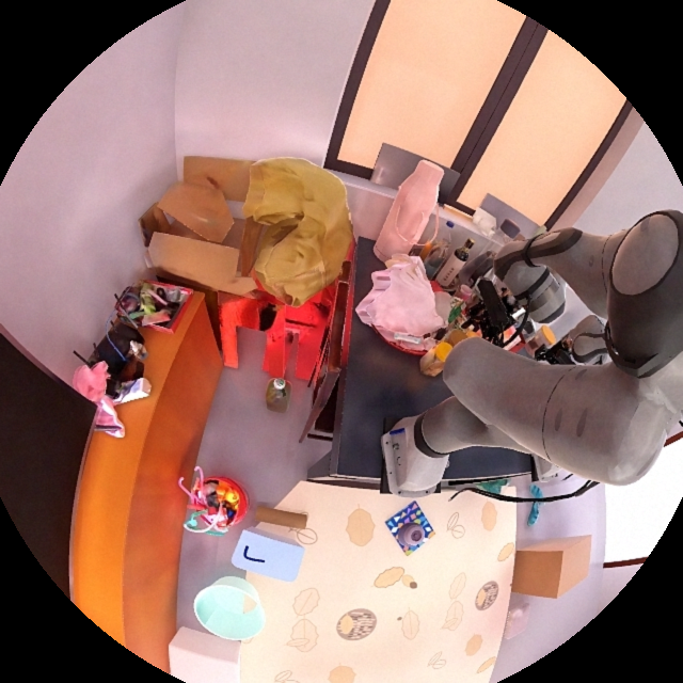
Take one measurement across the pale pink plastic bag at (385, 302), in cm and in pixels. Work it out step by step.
Actual span ≈ 25.8 cm
Edge pixels: (357, 313), (431, 286)
Apparent span = sqrt((431 - 357)^2 + (313 - 286)^2) = 79 px
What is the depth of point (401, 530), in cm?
107.1
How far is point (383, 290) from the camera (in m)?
0.758
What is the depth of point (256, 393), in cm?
136.4
